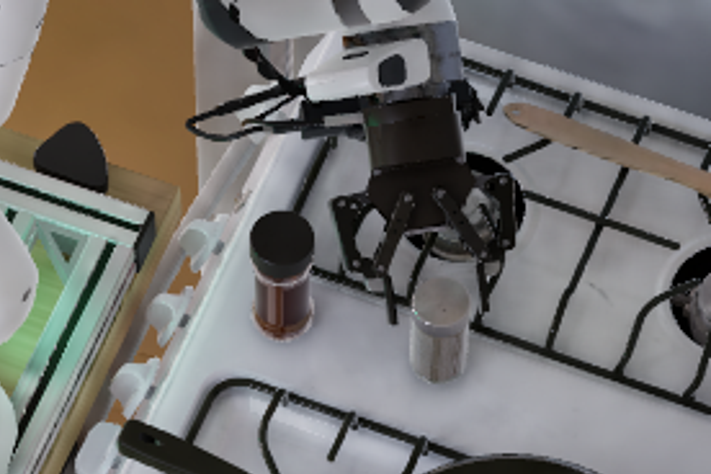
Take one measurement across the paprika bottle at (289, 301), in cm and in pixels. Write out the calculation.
True size ≈ 4.5 cm
Opposite edges: (252, 301), (311, 301)
Size in pixels = 311 - 252 = 59 px
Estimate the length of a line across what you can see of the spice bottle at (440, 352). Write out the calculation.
True size ≈ 4.4 cm
Opposite edges: (410, 352), (468, 352)
Size in pixels = 468 - 410 = 58 px
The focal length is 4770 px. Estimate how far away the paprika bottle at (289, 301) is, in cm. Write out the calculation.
Depth = focal length · true size / size in pixels = 4770 · 4.5 / 59 = 363.8 cm
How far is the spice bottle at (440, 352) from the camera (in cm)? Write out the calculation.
Depth = focal length · true size / size in pixels = 4770 · 4.4 / 58 = 361.9 cm
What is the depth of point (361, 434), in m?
3.665
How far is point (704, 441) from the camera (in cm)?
363.5
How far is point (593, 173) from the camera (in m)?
3.784
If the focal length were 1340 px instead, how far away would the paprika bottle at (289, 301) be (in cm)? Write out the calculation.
Depth = focal length · true size / size in pixels = 1340 · 4.5 / 59 = 102.2 cm
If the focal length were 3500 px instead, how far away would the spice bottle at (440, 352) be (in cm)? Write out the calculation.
Depth = focal length · true size / size in pixels = 3500 · 4.4 / 58 = 265.5 cm
